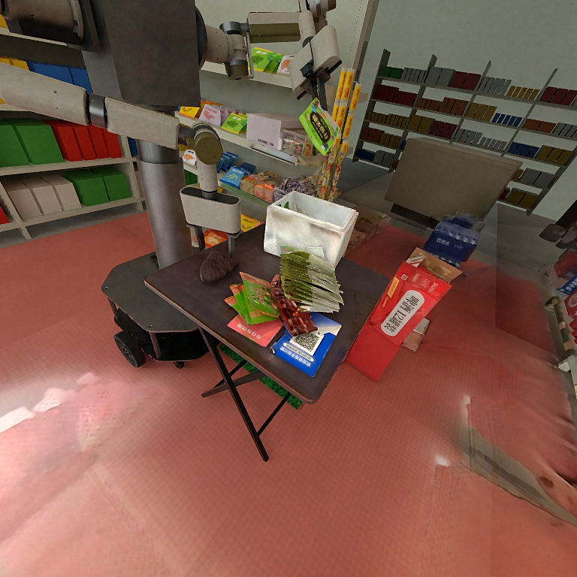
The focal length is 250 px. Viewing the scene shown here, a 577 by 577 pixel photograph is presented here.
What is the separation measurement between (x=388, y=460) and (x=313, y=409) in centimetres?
38.6

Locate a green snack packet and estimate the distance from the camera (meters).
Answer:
(312,122), 0.642 meters

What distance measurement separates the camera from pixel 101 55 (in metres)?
0.66

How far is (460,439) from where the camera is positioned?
1.25 m

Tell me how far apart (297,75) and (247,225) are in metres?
0.99

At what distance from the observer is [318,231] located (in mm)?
815

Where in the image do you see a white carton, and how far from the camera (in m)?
[261,132], 1.255 m

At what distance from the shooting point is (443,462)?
1.16 meters

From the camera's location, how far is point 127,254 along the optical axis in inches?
78.21

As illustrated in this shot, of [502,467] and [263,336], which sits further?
[502,467]

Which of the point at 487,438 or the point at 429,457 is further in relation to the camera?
the point at 487,438

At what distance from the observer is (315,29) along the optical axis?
31.74 inches

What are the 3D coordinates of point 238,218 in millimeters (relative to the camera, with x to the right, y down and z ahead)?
(-127, -179, 640)

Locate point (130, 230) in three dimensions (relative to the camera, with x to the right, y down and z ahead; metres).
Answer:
(-1.422, -0.524, 2.260)

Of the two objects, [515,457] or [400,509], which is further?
[515,457]

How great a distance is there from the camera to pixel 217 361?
2.805ft

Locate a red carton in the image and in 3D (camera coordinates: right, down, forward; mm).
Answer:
(369, 346), at (434, 313, 1352)

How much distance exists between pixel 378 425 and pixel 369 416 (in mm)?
54

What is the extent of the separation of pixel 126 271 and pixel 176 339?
17.02 inches

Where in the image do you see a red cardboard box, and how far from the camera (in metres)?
[413,284], 1.020 metres

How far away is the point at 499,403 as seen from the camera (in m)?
1.44

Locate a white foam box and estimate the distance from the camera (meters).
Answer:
(328,232), 0.802 meters

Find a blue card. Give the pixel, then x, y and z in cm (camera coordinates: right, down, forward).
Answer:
(308,345), at (5.0, 14.4, 63.6)
